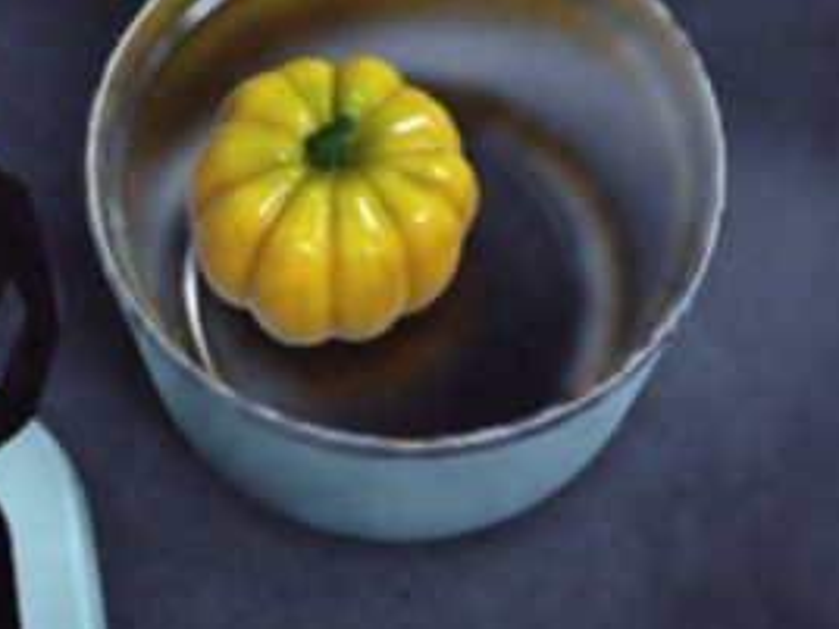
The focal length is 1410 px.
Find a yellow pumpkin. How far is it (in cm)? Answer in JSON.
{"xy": [370, 173], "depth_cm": 38.2}
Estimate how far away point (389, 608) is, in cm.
39.0
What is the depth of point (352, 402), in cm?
41.2
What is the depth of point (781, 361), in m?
0.42
